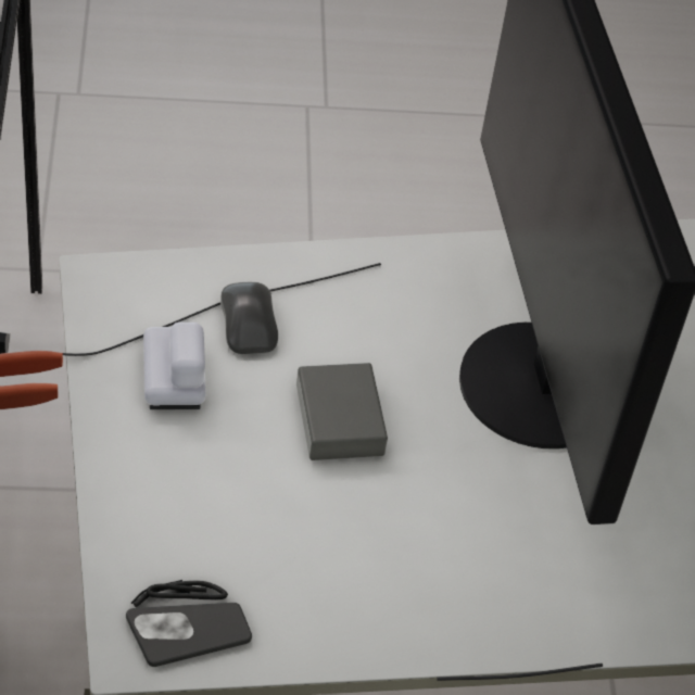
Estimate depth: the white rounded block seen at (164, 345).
Close to 2.12 m.
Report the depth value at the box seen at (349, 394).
It's 2.10 m away.
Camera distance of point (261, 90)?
Point (261, 90) sits about 3.63 m away.
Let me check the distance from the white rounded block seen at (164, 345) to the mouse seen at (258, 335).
roughly 0.12 m
